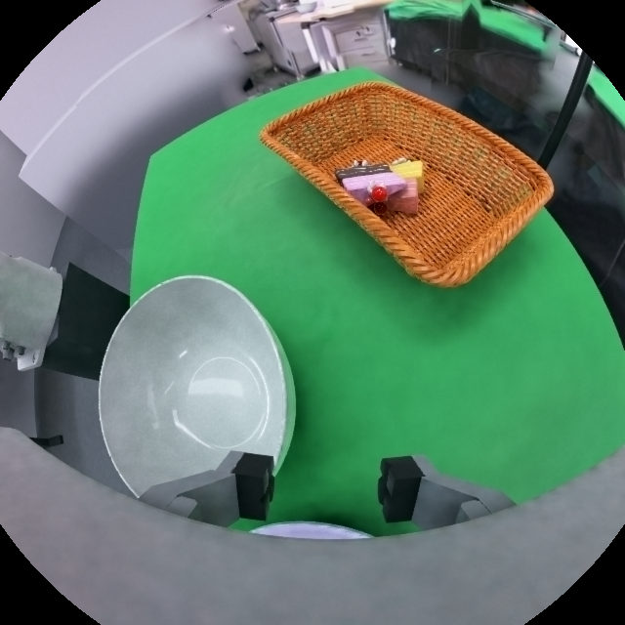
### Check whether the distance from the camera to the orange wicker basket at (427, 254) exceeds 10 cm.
yes

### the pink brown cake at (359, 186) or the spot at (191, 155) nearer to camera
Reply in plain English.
The pink brown cake at (359, 186) is closer to the camera.

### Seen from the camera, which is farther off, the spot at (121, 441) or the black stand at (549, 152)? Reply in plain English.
I think the black stand at (549, 152).

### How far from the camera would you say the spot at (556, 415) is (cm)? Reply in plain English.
It's about 16.9 cm away.

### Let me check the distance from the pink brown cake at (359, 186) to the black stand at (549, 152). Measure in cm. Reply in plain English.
About 43.5 cm, straight-line.

